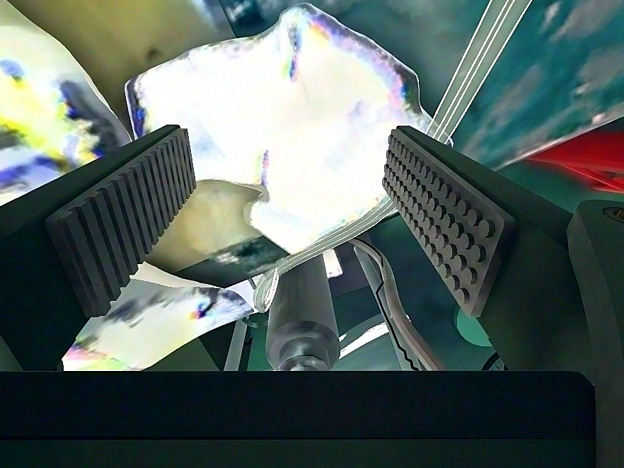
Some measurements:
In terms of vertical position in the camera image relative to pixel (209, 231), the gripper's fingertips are further up.
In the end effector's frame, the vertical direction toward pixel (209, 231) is down.
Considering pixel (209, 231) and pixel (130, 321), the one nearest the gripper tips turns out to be pixel (209, 231).
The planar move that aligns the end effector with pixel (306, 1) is 0 in to the right and 2 in up.
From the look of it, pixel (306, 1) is 7 in from the camera.
